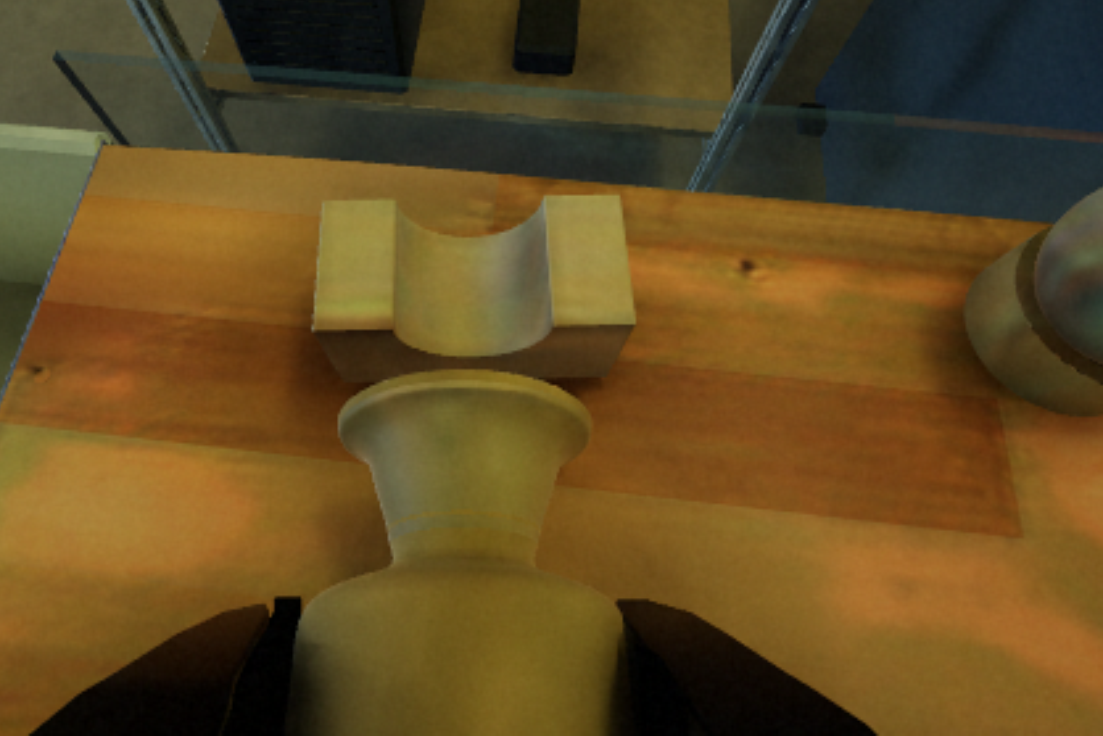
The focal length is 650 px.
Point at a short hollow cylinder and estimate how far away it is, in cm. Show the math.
Location: (1004, 320)
Edge pixels: (995, 261), (1091, 416)
Apparent size = sqrt((1091 - 995)^2 + (416 - 261)^2) = 182 px
Actual size ≈ 3.8 cm
Distance from the camera = focal length * actual size / apparent size = 650 * 3.8 / 182 = 13.6 cm
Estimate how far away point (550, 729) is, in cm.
7.0
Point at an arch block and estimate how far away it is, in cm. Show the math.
Location: (523, 280)
Edge pixels: (314, 292), (630, 285)
Apparent size = sqrt((630 - 314)^2 + (292 - 285)^2) = 316 px
Actual size ≈ 6.0 cm
Distance from the camera = focal length * actual size / apparent size = 650 * 6.0 / 316 = 12.3 cm
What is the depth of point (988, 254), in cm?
15.8
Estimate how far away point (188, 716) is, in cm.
6.2
